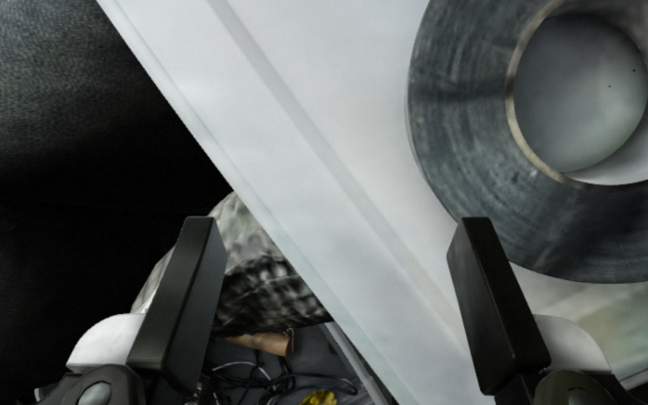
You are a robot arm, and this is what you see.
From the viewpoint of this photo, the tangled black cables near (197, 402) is 68.6 cm away.
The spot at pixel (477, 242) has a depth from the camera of 8.2 cm.
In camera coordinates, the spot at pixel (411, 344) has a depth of 20.1 cm.
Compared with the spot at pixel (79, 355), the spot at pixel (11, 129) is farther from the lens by 19.1 cm.
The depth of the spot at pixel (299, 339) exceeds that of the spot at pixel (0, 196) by 32.5 cm.
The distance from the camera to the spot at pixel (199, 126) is 20.4 cm.
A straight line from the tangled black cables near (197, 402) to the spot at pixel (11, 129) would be 61.0 cm long.
